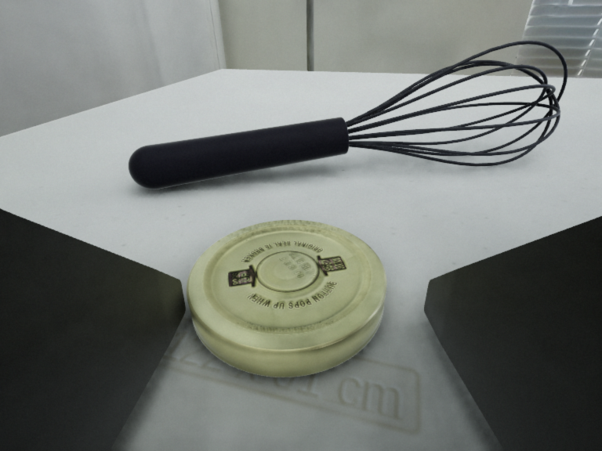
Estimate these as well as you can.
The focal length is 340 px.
The distance between the lens and point (278, 414) is 3.3 in.
From where the picture was taken, the whisk at (194, 163) is about 7.0 in away.
In camera coordinates, point (235, 218) has a depth of 6.4 in.
Between point (378, 175) and the gold jar lid at (266, 302), the greater distance from the camera belongs to point (378, 175).
Point (277, 19) appears at a camera distance of 35.6 in.
The z-distance from the camera to point (286, 225) is 5.4 in.
